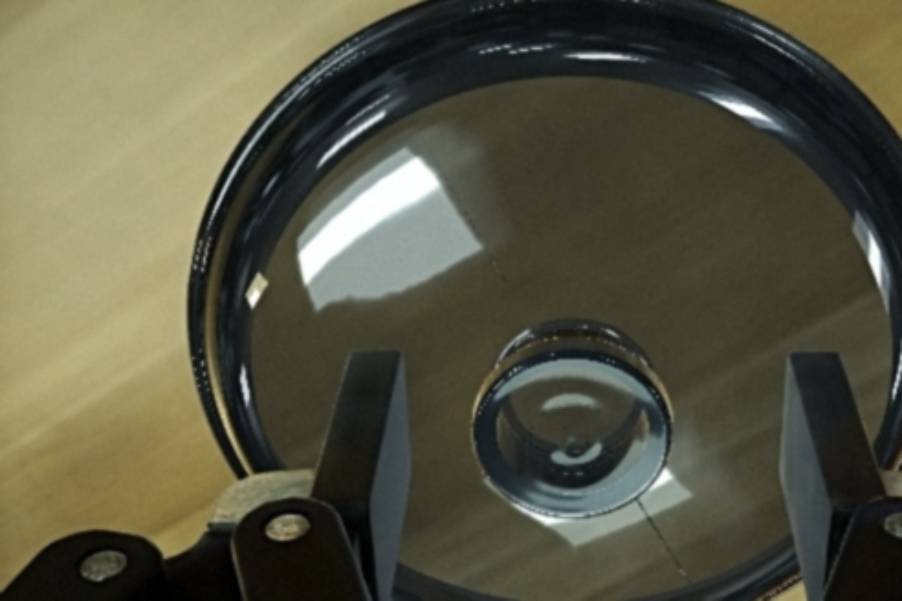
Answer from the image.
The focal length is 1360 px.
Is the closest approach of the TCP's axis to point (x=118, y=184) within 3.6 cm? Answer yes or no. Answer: no
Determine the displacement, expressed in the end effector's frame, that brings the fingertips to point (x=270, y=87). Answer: left: 4.8 cm; up: 3.8 cm; forward: 2.6 cm
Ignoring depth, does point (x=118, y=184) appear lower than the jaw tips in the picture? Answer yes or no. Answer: no
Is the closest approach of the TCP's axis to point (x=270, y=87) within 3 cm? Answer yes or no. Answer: no
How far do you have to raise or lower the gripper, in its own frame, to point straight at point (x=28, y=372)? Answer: down: 1.1 cm
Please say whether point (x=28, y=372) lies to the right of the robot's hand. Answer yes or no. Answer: no
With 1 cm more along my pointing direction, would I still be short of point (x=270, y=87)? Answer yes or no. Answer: yes
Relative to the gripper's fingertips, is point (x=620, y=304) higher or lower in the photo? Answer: higher
